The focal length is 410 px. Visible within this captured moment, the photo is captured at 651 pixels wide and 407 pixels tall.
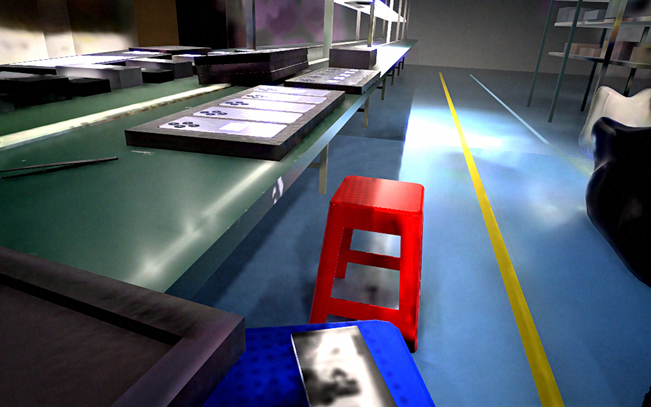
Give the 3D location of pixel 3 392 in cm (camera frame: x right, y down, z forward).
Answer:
(-12.7, 7.5, 16.3)

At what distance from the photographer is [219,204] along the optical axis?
1.227 feet

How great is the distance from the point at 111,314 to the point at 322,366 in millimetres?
401

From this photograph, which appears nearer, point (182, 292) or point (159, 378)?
point (159, 378)

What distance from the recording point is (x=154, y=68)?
1173 millimetres

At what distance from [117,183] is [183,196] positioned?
0.258 feet

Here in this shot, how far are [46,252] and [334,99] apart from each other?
63.3cm

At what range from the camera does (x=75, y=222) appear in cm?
32.9

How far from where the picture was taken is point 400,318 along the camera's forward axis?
1.272 m

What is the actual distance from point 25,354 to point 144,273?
90 mm

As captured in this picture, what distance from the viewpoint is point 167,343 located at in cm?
19.0

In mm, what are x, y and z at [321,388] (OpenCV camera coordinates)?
(-5, 233, 517)

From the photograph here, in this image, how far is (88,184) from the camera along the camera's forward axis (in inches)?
15.90

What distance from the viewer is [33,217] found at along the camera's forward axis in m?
0.333

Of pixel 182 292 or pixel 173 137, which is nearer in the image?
pixel 182 292

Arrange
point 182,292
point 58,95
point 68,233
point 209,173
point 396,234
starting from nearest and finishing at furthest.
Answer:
point 182,292, point 68,233, point 209,173, point 58,95, point 396,234

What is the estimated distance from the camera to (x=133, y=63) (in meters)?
1.226
